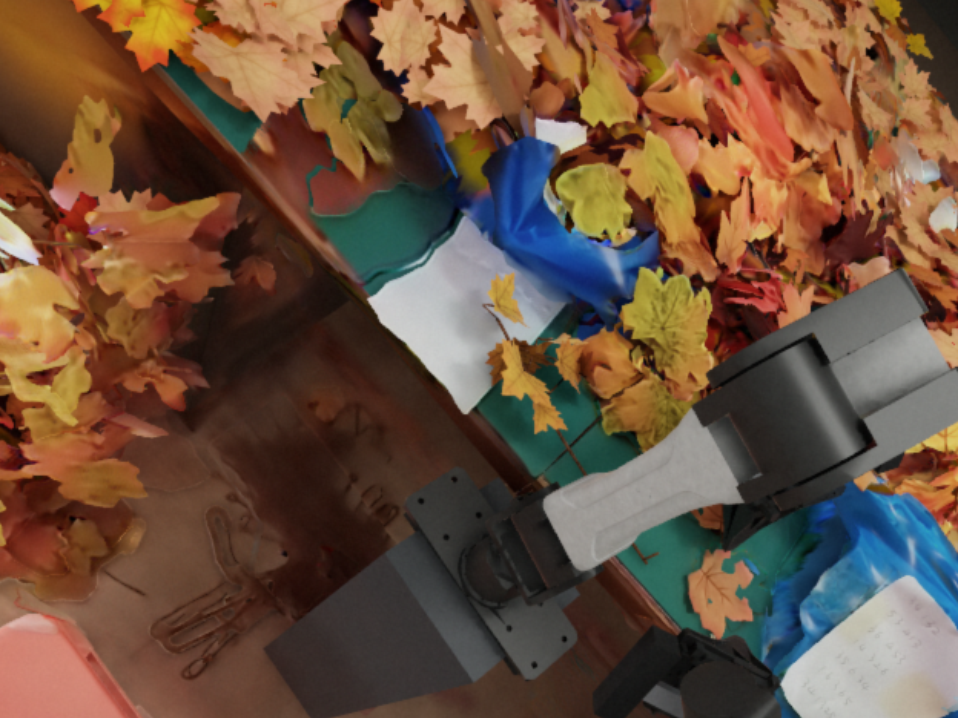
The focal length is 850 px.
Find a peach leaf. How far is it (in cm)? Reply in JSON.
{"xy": [706, 579], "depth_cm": 88.9}
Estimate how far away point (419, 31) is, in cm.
89.2
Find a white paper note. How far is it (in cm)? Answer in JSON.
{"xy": [862, 680], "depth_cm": 85.7}
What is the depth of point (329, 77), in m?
0.872
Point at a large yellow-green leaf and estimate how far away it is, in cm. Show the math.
Position in the image: (653, 318)
Edge pixels: (648, 346), (706, 306)
Apparent span = sqrt((706 - 648)**2 + (346 - 306)**2) = 70 px
True span ~ 7.7 cm
Depth = focal length * true span / apparent span = 850 * 7.7 / 70 = 93.5 cm
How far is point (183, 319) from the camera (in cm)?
106.8
